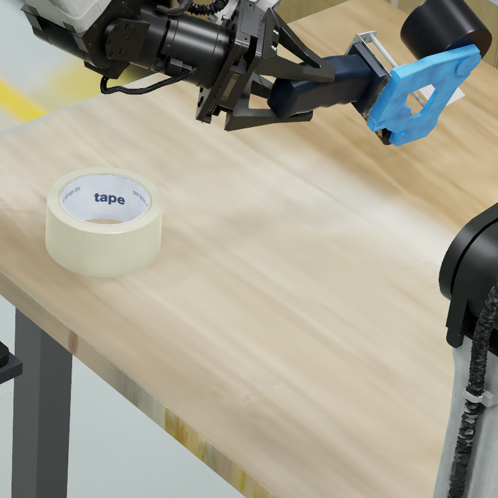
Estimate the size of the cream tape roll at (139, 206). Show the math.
Physical span: about 10.0 cm
Edge pixels: (46, 220), (161, 224)
Span in pixels = sqrt((161 - 46)^2 + (224 - 220)^2) = 115 px
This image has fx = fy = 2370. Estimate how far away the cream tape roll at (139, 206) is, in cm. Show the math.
Distance from the camera = focal length * physical span / span in pixels = 2370 * 10.0 / 115 = 206.1 cm
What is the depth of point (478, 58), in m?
2.19
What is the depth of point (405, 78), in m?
2.13
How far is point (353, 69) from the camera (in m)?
2.12
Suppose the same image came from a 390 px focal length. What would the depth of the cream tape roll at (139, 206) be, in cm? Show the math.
Distance from the camera = focal length * physical span / span in pixels = 390 * 10.0 / 115 = 33.9 cm
